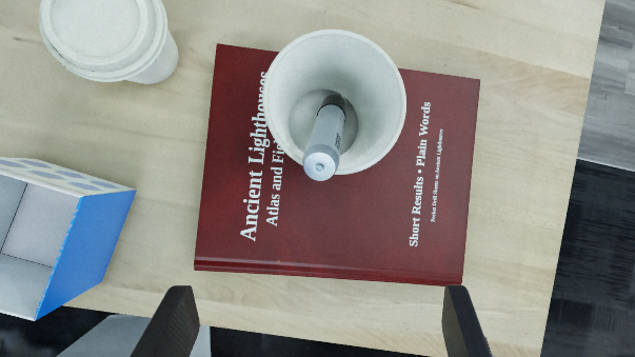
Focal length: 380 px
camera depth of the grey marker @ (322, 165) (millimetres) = 209
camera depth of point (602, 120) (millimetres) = 1304
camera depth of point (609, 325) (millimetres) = 1320
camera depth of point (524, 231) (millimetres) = 393
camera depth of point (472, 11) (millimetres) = 386
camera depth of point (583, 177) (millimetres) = 1305
